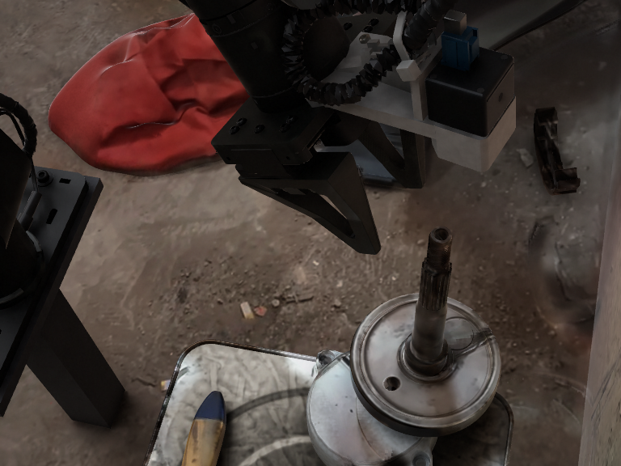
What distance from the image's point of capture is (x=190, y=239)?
1065 mm

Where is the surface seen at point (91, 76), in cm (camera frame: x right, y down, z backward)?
(-26.2, -18.8, -114.6)

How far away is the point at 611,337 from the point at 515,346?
0.182 metres

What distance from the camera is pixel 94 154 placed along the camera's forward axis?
1127 mm

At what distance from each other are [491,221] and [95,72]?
0.502 metres

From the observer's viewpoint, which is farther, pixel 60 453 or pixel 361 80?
pixel 60 453

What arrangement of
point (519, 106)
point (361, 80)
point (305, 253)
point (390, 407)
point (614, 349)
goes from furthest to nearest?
point (519, 106), point (305, 253), point (614, 349), point (390, 407), point (361, 80)

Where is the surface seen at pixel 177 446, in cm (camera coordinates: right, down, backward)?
(-9.2, 14.7, -66.0)

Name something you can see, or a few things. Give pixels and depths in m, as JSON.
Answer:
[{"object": "silver disc", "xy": [408, 343], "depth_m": 0.614}, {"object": "dark brake shoe", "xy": [552, 179], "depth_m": 1.027}, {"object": "yellow handled paint brush", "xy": [200, 453], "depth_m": 0.637}]

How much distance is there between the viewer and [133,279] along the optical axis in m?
1.044

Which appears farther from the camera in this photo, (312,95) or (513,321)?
(513,321)

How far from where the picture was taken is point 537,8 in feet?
2.702

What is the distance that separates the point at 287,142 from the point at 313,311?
1.898 feet

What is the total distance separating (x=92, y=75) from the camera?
1.146 meters

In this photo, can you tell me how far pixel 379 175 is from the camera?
3.495ft

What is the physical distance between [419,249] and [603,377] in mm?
286

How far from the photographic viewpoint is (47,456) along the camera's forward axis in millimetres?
942

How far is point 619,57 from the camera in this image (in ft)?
3.767
